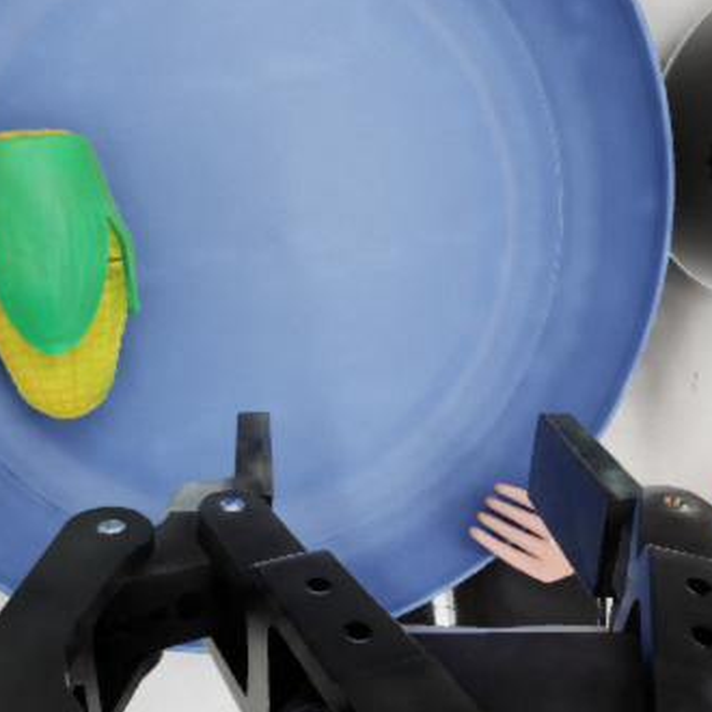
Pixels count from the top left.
Is it point (516,331) or the corn cob toy near (48,234) that's closer to the camera? -> The corn cob toy near (48,234)
Is point (65,335) in front of point (432,672), as seen from the camera? (Y/N) -> N
Need to know the nearer one: point (124,639) or the pink utensil near (551,555). -> Point (124,639)
What is the depth value of point (272,182) (centimetres)? Round it. -> 24 cm
how far apart point (272,182) and the pink utensil near (551,555)
Give it in centimetres. Round it. -> 15 cm
Work out how far point (628,229) is from the camera's viewpoint. Give it in centimetres. Round it. -> 26 cm
